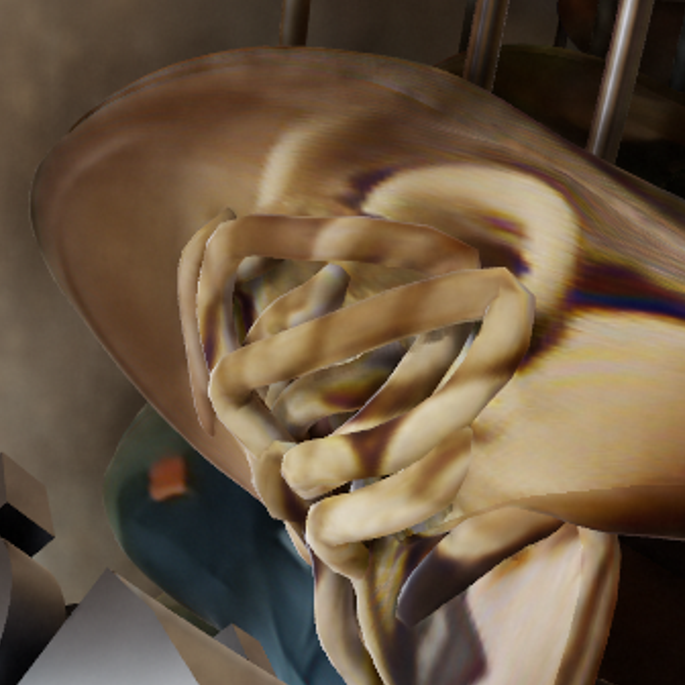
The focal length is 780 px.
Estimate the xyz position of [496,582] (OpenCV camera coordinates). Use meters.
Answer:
(0.017, 0.026, 0.081)

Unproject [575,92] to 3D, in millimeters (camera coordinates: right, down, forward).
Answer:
(91, -98, 287)

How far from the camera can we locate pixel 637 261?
0.321 ft

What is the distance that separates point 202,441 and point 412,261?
105 mm

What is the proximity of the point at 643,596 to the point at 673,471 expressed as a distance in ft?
0.352

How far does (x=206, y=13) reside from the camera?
0.256m

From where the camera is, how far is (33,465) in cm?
26.5

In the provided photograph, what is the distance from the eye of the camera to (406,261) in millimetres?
99

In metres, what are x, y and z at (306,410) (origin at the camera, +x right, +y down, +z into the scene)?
(-0.005, 0.009, 0.105)

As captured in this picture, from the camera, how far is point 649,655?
5.78 inches

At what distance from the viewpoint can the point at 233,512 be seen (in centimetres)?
23.2

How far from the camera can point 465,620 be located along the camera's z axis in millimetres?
84

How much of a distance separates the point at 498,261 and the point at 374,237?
16 mm

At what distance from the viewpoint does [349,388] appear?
9.8cm

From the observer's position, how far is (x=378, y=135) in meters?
0.126

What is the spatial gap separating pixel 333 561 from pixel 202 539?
0.148 meters
